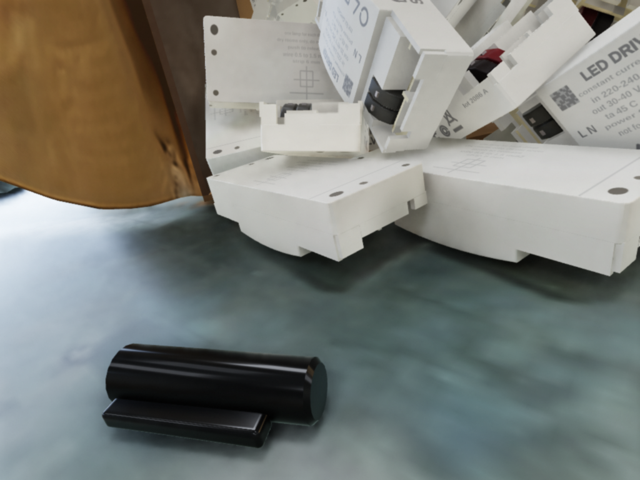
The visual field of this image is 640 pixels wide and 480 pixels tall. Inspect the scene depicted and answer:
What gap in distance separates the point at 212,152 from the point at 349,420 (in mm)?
149

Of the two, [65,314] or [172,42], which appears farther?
[172,42]

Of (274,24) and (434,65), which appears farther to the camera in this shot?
(274,24)

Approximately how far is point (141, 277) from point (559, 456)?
135 mm

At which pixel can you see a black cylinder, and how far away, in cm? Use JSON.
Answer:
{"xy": [164, 390], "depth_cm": 7.5}

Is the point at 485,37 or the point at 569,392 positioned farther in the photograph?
the point at 485,37

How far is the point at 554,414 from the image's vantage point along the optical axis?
0.07m

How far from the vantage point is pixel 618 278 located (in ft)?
0.31

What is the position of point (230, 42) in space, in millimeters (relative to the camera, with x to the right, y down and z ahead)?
(-40, -89, 177)

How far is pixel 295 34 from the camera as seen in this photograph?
0.18m

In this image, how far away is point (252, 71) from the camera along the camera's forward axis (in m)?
0.18

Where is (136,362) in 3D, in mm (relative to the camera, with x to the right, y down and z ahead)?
(-37, 25, 79)

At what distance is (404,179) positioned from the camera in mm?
114

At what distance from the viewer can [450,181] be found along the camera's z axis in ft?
0.37

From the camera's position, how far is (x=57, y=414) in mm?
88

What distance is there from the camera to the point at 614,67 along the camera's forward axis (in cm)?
10.0

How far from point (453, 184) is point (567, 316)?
0.146 feet
